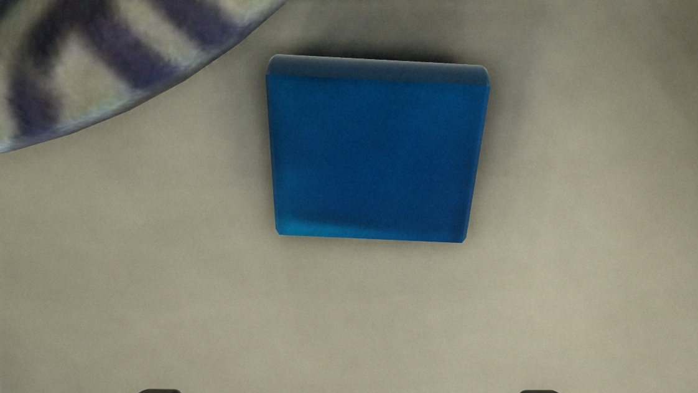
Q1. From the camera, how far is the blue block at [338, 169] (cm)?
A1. 12.1

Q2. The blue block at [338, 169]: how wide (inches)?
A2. 1.1

